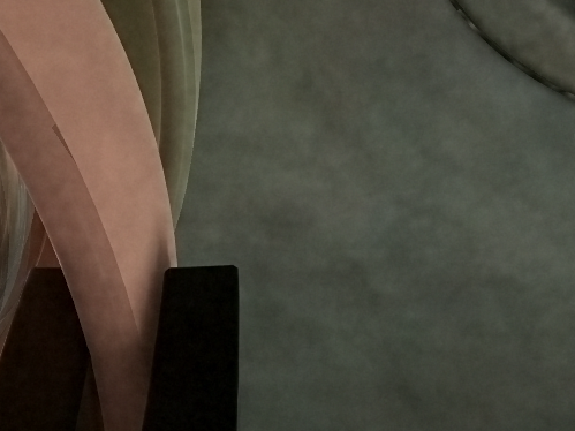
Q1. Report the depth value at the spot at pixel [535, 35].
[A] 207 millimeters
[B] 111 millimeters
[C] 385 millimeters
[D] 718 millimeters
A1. A

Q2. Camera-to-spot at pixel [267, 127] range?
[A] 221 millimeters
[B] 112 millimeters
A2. A

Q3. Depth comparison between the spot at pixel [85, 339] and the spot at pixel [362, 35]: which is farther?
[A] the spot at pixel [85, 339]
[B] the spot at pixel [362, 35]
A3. B

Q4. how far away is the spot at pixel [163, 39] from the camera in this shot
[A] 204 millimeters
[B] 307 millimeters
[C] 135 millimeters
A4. C

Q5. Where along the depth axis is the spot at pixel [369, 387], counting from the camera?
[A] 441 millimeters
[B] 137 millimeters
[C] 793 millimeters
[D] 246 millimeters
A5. D

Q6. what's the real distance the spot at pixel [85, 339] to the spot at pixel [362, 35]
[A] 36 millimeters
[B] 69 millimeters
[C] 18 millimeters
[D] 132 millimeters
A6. D

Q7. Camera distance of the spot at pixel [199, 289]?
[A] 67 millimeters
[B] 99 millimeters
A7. B

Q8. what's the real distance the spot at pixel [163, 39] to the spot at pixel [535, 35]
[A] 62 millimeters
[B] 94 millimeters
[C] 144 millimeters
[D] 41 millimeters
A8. B

